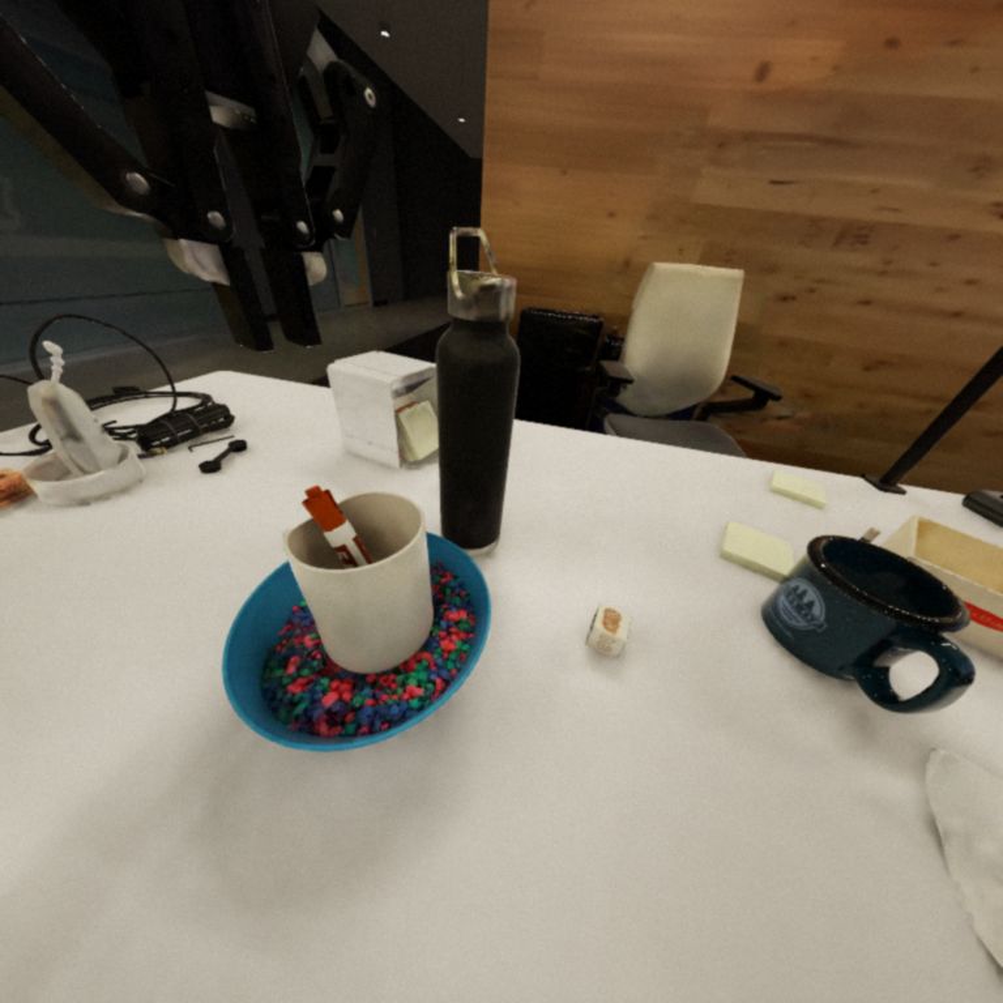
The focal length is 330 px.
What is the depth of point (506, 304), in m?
0.246
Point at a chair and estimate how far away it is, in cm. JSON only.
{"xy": [671, 365], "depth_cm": 139.9}
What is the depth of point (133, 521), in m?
0.376
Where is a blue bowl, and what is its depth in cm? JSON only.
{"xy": [242, 684], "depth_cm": 19.9}
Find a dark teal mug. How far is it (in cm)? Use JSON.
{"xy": [857, 584], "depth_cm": 32.8}
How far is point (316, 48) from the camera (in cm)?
12.5
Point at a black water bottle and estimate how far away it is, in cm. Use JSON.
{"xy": [470, 485], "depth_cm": 31.8}
